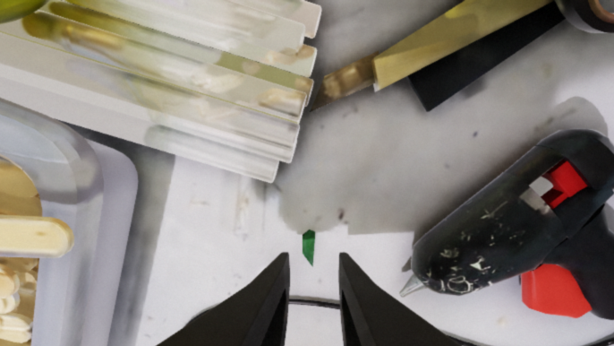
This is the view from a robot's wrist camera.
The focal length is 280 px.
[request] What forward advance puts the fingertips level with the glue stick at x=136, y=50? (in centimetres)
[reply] 1.4 centimetres ahead.
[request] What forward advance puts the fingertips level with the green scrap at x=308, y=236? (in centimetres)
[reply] 1.8 centimetres ahead.
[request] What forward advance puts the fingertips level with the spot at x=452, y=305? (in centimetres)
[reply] 1.2 centimetres ahead.
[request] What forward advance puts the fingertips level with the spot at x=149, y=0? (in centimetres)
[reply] 1.8 centimetres ahead.
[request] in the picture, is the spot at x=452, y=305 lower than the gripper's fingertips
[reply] Yes.
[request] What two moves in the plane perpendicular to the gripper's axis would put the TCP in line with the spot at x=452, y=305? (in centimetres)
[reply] In the end effector's frame, pointing the fingers straight at the spot at x=452, y=305 calls for a shift of 6.9 centimetres right and 3.4 centimetres down.
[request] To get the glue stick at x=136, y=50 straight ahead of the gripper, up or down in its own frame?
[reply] To aim directly at the glue stick at x=136, y=50, the end effector must shift, in its own frame, up.
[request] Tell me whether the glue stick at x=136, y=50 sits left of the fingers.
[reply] Yes.
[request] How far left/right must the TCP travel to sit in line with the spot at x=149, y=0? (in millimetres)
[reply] 56 millimetres left to line up with the spot at x=149, y=0.
